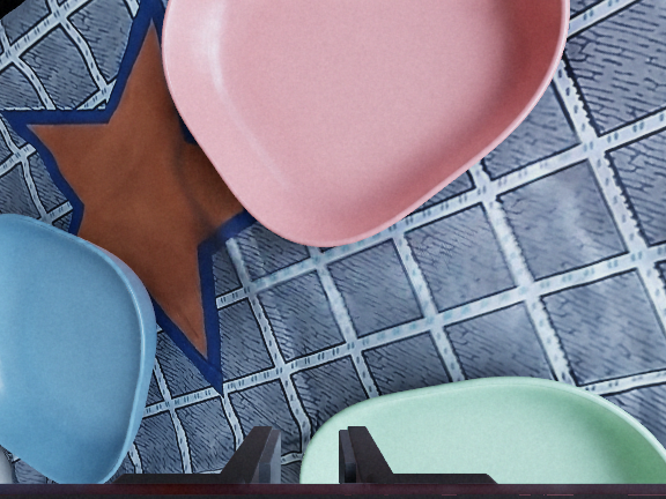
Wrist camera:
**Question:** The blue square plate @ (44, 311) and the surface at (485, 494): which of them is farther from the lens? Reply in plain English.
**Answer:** The blue square plate @ (44, 311), I'd say.

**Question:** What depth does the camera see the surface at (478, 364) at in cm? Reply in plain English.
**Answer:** About 20cm from the camera.

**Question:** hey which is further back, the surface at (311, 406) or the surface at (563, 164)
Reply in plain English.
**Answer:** It would be the surface at (311, 406).

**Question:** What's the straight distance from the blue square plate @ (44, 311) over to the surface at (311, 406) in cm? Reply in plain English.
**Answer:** My estimate is 18cm.

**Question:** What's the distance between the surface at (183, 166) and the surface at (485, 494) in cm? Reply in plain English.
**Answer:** Best guess: 21cm.

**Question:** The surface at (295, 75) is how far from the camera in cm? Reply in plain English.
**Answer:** 21cm, roughly.

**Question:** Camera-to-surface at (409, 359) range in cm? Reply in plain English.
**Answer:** I'd say 21cm.

